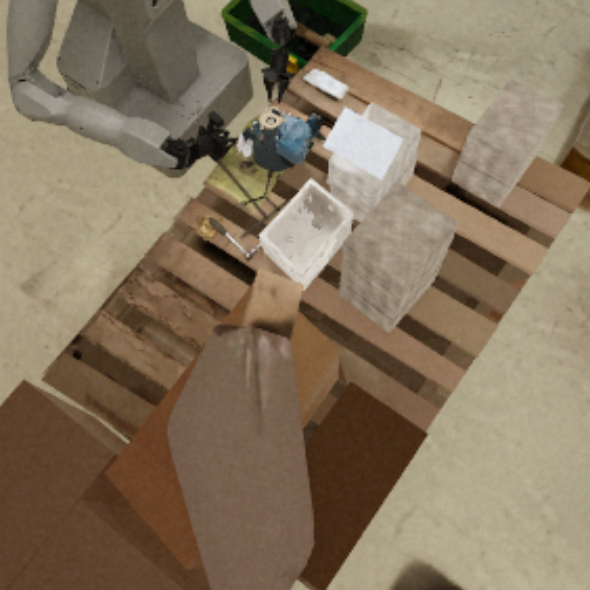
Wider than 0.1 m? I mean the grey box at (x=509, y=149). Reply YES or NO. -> YES
